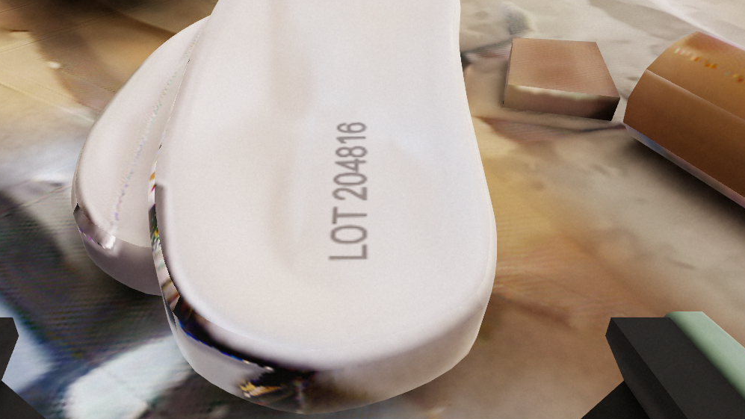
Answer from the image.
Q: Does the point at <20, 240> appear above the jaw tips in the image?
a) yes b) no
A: a
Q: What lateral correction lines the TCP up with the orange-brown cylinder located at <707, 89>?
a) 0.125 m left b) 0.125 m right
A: b
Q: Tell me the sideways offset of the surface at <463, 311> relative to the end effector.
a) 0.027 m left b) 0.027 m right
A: b
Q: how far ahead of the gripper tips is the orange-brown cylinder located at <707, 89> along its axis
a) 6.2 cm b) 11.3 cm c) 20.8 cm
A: b
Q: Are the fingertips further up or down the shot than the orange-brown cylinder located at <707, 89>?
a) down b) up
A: a
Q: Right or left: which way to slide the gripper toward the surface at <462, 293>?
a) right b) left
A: a
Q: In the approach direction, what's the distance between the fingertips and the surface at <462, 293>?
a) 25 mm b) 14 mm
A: b
